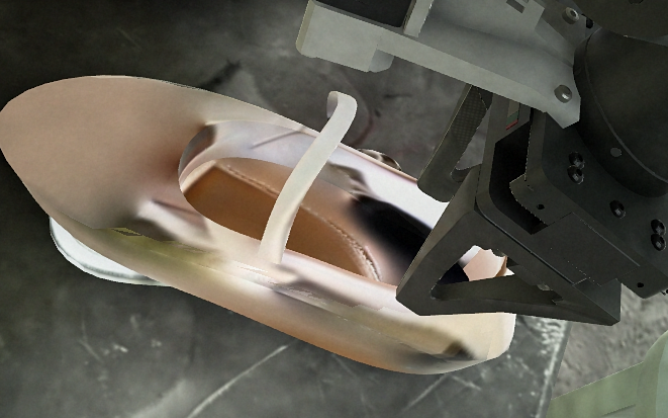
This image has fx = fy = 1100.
**Question:** What is the direct line distance between the flat shoe near x=323, y=282 and the surface at x=543, y=25 (m)?
**Answer:** ~0.170m

**Question:** Which is closer to the camera if you compare the surface at x=156, y=189 and the surface at x=522, y=256?
**Answer:** the surface at x=522, y=256

**Question:** The flat shoe near x=323, y=282 — depth (m)?
**Answer:** ~0.471m

**Question:** In terms of depth, which comes first from the camera: the surface at x=33, y=106 or the surface at x=615, y=173?
**Answer:** the surface at x=615, y=173

**Question:** So how far away from us is the surface at x=71, y=152 in this picture (m)?
**Answer:** ~0.505m

**Question:** What's the camera depth reading for the surface at x=543, y=25 (m)?
**Answer:** ~0.343m

**Question:** From this vantage point, how far off is the surface at x=536, y=296 (m)?
**Answer:** ~0.373m

